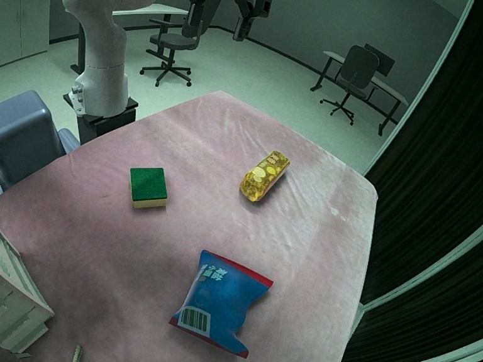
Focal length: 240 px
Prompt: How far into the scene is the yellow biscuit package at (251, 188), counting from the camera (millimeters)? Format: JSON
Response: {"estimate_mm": 498}

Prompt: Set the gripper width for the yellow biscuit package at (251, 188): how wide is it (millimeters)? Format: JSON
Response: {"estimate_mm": 63}

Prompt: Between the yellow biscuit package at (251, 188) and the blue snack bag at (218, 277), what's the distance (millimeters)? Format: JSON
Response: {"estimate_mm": 220}

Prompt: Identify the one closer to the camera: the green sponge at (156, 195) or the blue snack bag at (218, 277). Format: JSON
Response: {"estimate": "blue snack bag"}

